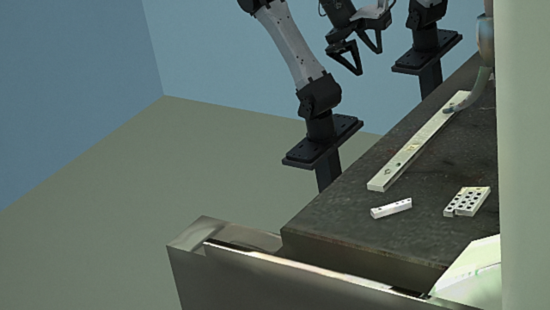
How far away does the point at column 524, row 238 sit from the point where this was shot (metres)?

The camera is 2.12 m from the point at column 524, row 238.

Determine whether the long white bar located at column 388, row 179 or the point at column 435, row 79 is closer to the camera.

It's the long white bar located at column 388, row 179.

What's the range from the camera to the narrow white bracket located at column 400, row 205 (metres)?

Maybe 2.64 m.

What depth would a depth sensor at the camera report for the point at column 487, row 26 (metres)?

Roughly 2.78 m.

